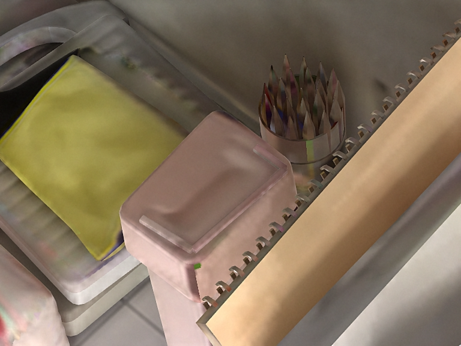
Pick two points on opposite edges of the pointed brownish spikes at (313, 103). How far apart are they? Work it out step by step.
Actual span ≈ 4.6 cm
Endpoints: (263, 86), (345, 114)
Span in the image = √((345 - 263)² + (114 - 86)²) = 87 px
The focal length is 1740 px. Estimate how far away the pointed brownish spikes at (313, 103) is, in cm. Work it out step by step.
Distance = focal length × actual span / span in the image = 1740 × 4.6 / 87 = 92.0 cm
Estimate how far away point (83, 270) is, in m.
0.984
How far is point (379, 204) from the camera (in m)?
0.721
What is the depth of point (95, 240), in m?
0.976
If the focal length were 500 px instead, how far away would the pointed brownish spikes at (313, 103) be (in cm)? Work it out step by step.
Distance = focal length × actual span / span in the image = 500 × 4.6 / 87 = 26.4 cm
